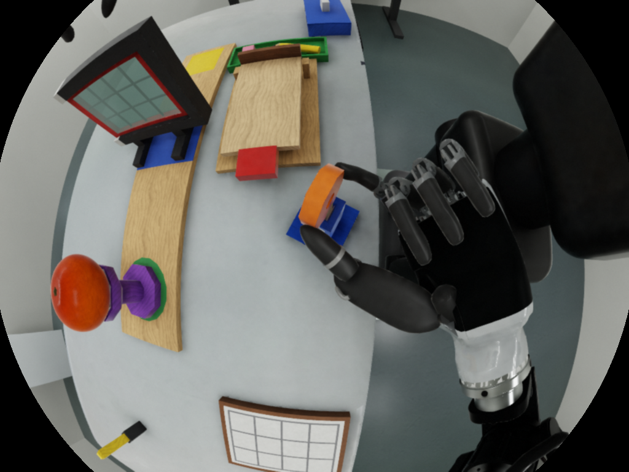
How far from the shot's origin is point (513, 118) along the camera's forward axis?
0.990m

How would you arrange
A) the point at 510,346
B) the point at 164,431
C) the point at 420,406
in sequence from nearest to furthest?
1. the point at 510,346
2. the point at 164,431
3. the point at 420,406

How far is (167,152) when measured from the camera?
24.6cm

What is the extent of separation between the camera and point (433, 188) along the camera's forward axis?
0.102m

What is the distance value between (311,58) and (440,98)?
1220mm

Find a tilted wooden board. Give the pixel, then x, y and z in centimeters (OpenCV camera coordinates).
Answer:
(268,121), at (-4.9, -12.1, 21.1)

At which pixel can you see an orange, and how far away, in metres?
(85,308), 0.105 metres

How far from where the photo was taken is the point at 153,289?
204 mm

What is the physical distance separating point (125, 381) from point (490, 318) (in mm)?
452

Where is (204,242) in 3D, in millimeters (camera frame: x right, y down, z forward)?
(-125, 7, 233)

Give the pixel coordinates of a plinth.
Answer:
[139, 279]

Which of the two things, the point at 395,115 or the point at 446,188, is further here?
the point at 395,115

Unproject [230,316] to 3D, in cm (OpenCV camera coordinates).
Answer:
(-9.1, 8.7, 21.9)

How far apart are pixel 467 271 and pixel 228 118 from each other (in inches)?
10.53

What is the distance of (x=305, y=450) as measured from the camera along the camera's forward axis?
175 mm

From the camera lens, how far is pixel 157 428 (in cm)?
19.1

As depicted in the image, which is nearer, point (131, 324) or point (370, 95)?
point (131, 324)

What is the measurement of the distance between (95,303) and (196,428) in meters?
0.223

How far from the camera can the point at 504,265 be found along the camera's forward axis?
0.304 feet

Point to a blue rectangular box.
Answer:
(331,30)

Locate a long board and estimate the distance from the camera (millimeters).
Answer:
[158, 186], 238 millimeters

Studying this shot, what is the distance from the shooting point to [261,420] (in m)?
0.185
